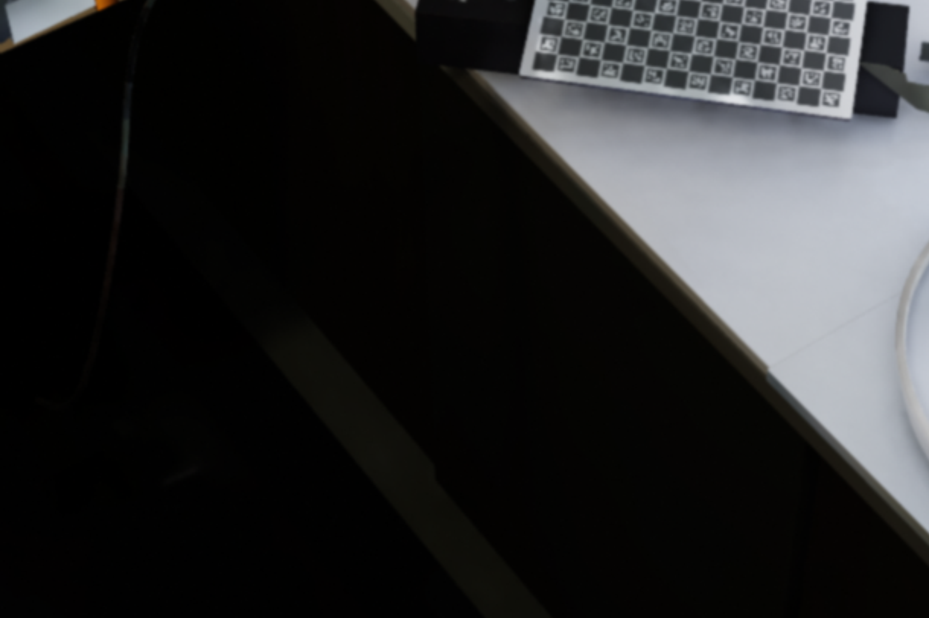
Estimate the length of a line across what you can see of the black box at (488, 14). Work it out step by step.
Actual span ≈ 10.7 cm
Endpoints: (415, 6), (531, 19)
Span in the image = √((531 − 415)² + (19 − 6)²) = 117 px
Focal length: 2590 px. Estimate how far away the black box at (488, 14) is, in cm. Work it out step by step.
Distance = focal length × actual span ÷ span in the image = 2590 × 10.7 ÷ 117 = 236.9 cm
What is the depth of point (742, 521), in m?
2.364
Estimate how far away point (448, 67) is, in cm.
246.0
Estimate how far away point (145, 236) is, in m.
3.420
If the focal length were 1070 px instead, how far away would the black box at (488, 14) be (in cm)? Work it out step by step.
Distance = focal length × actual span ÷ span in the image = 1070 × 10.7 ÷ 117 = 97.9 cm
